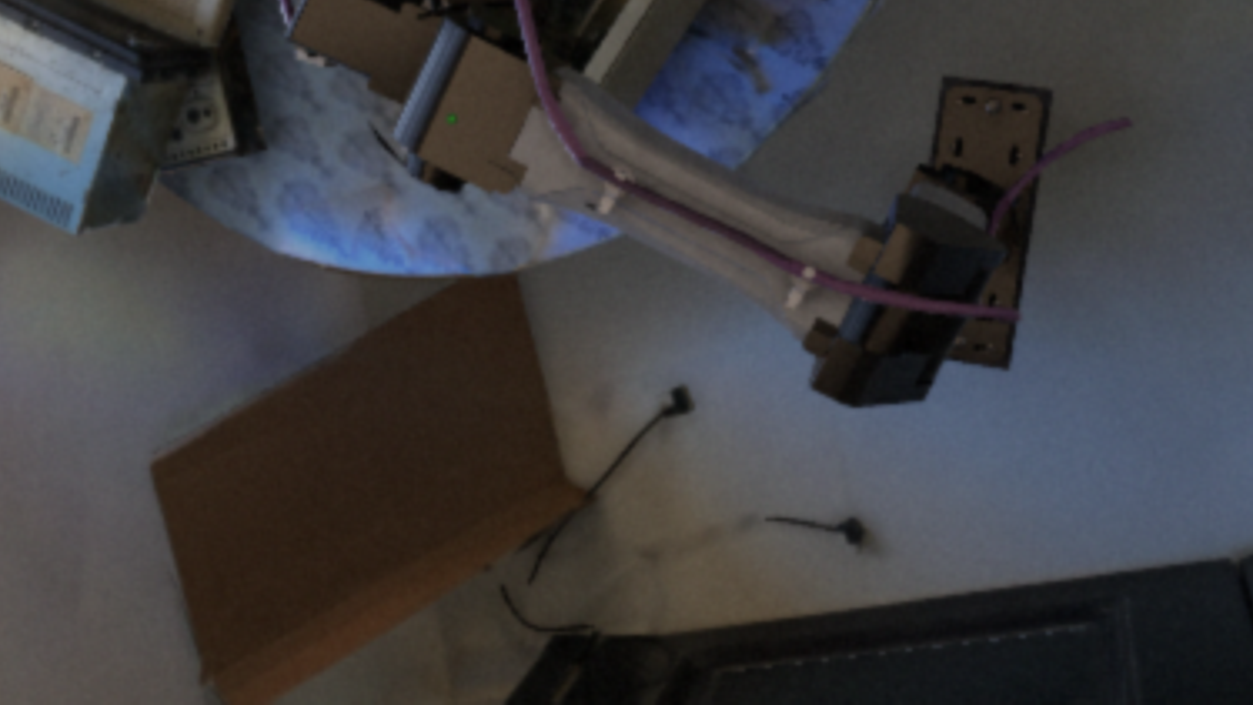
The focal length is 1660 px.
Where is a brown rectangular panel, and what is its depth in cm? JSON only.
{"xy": [442, 415], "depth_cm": 191.1}
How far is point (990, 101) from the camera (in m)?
1.20
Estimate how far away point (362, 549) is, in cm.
178.9
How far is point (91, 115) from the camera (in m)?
1.26
